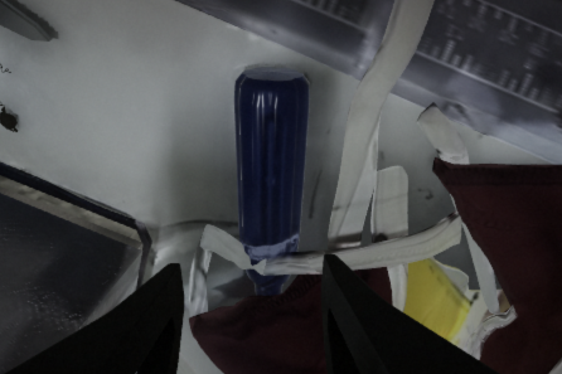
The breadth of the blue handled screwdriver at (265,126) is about 2 centimetres.
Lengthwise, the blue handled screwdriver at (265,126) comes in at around 6 centimetres.
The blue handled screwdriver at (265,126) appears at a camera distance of 14 centimetres.
